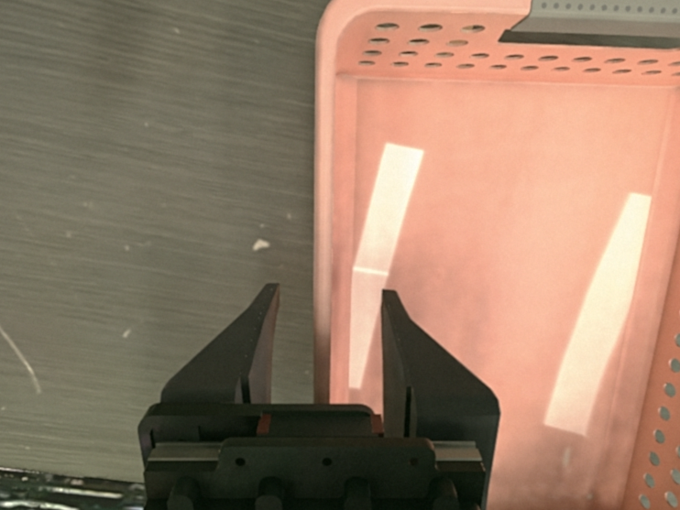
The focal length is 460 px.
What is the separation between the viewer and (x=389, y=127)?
0.762ft

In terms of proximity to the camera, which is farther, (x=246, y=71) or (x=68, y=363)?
(x=68, y=363)

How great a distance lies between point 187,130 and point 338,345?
0.512 feet

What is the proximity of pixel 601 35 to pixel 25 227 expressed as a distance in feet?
1.23

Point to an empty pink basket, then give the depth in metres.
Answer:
(518, 265), 0.257 metres

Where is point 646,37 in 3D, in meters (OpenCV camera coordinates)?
(0.193, -0.137, 0.300)

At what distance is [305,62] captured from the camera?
0.914 feet

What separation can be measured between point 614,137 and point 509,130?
0.06 meters

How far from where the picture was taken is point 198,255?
29.9 cm

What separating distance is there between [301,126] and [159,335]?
6.53 inches

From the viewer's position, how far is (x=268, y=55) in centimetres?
27.5

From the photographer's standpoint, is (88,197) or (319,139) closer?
(319,139)

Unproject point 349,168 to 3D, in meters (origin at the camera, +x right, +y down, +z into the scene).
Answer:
(0.005, -0.043, 0.234)

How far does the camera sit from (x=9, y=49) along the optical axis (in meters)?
0.26

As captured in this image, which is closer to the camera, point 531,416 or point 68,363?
point 531,416

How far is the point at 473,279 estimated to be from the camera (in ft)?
0.84

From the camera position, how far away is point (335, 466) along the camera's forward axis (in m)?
0.11

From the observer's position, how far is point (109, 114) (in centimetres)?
27.2
